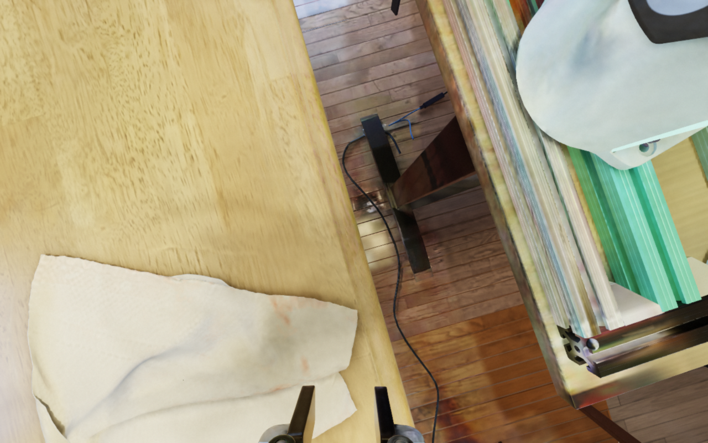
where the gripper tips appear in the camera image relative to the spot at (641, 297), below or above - below
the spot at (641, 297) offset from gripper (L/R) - 26.3 cm right
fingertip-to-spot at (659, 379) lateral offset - 31.8 cm right
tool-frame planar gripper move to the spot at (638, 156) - 24.6 cm right, 15.6 cm up
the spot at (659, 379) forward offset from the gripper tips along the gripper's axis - 12.4 cm
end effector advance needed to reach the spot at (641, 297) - 8.9 cm
